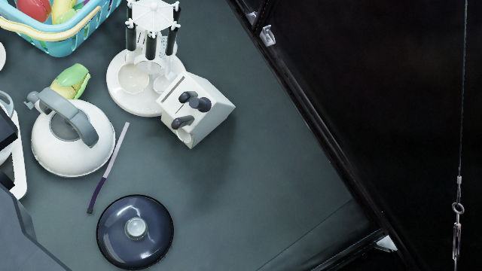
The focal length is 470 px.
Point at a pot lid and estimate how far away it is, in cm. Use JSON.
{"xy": [130, 220], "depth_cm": 70.3}
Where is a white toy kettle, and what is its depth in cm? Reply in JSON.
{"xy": [47, 145], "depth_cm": 68.9}
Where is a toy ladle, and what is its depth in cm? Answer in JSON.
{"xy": [129, 74], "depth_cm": 78.2}
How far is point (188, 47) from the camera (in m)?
0.878
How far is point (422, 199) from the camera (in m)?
0.707
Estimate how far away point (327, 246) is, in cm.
78.2
